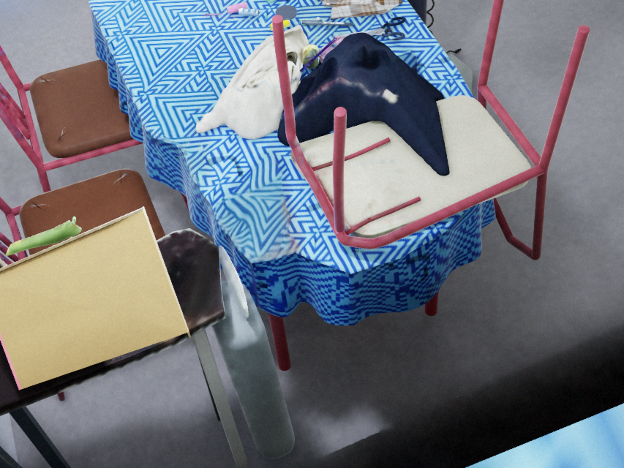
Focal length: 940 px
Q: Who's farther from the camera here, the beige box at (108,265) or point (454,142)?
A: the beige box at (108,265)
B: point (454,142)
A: B: point (454,142)
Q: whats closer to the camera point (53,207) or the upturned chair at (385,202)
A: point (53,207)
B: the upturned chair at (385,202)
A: B: the upturned chair at (385,202)
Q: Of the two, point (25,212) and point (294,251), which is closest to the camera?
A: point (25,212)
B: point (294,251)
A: B: point (294,251)
